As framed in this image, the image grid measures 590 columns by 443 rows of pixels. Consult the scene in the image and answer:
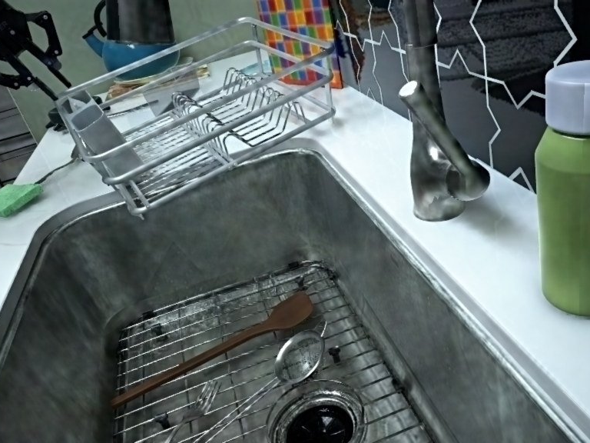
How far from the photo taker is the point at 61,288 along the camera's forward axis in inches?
29.24

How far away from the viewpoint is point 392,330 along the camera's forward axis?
2.110 feet

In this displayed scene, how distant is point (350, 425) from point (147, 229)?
1.446 feet

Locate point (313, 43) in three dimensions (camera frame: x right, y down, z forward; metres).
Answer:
(0.029, -0.273, 0.790)

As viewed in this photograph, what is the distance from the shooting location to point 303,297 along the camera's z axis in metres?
0.80

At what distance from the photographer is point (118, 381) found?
0.76 meters

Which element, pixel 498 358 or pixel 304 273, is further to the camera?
pixel 304 273

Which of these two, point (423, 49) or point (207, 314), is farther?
point (207, 314)

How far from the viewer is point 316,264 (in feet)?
2.99

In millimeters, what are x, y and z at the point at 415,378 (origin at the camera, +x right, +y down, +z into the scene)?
(144, 187, 603)

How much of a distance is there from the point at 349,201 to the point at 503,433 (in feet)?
1.15

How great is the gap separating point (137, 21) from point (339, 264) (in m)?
0.58

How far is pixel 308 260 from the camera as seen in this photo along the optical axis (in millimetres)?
912

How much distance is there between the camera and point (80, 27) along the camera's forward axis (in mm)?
1472

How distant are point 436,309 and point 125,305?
58.3cm

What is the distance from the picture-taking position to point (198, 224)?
859 mm

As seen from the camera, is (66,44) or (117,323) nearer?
(117,323)
